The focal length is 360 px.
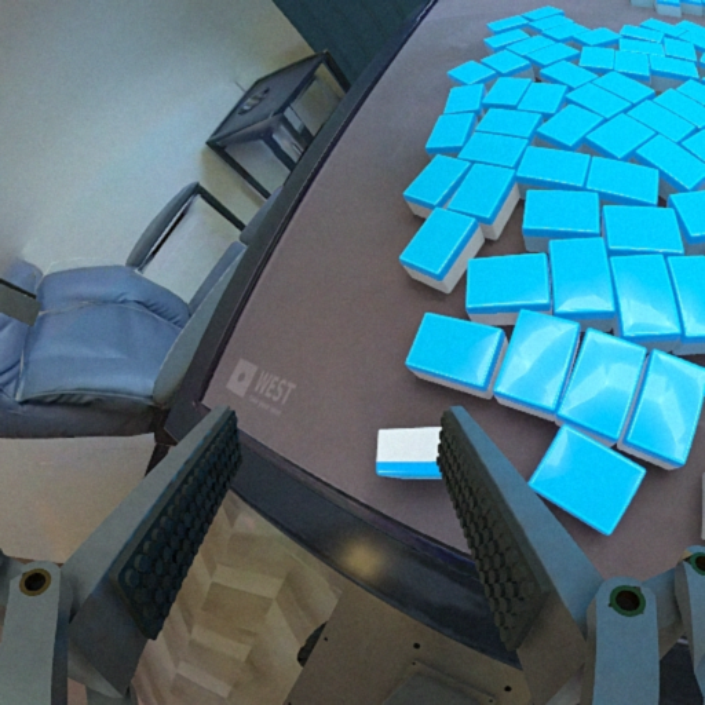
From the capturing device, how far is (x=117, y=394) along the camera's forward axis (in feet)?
1.565

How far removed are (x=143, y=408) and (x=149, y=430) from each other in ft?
0.168

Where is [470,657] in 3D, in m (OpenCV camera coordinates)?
(0.200, 0.517, 0.443)

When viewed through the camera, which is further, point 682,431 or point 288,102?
point 288,102

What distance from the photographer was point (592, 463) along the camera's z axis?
0.139 meters

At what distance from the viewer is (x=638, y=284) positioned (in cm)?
15.2

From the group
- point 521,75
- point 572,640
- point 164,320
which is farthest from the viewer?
point 164,320

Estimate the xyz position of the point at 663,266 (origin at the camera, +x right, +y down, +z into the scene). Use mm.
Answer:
(172, -48, 146)

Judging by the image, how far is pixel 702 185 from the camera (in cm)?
14.5

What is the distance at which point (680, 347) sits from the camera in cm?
14.0

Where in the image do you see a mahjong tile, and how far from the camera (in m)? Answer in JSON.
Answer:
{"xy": [596, 401], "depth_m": 0.148}

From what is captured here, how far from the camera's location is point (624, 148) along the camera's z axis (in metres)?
0.177

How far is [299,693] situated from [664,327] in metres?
0.902

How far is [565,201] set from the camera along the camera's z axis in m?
0.191

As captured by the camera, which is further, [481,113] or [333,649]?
[333,649]

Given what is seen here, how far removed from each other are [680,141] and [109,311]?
3.230ft

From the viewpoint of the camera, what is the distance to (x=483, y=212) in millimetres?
221

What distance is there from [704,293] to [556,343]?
0.313 feet
